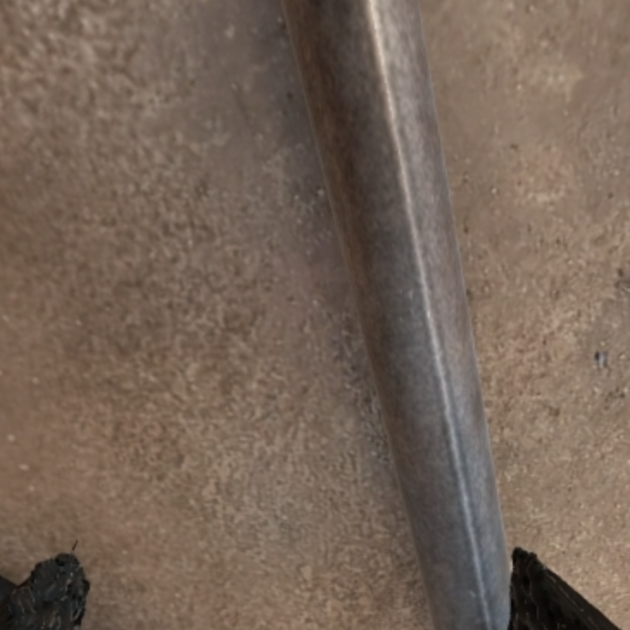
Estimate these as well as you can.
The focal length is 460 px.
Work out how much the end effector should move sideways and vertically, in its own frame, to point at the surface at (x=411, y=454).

It's 6.3 cm right and 8.1 cm down.

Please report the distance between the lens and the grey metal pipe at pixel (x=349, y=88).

Estimated at 18.8 cm.

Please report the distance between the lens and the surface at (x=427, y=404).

Estimated at 23.2 cm.

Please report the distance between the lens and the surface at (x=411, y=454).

Estimated at 24.8 cm.

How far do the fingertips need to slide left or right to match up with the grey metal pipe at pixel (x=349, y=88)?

2.2 cm right, approximately.

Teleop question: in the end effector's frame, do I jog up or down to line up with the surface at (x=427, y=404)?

Go down.

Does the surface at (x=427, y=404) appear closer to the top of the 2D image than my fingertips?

Yes.

